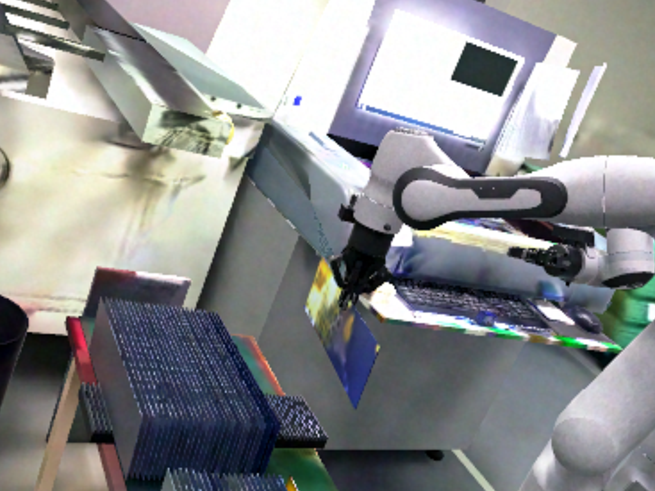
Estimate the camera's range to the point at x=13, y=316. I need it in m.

~1.64 meters

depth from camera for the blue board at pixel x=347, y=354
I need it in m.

~1.34 meters

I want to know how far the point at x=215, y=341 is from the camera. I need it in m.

~1.44 meters

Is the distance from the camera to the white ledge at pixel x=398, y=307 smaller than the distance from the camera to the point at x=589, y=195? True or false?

False

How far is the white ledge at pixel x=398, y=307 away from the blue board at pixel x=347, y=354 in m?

~0.35 meters

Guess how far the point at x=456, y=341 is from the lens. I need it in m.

~2.19 meters

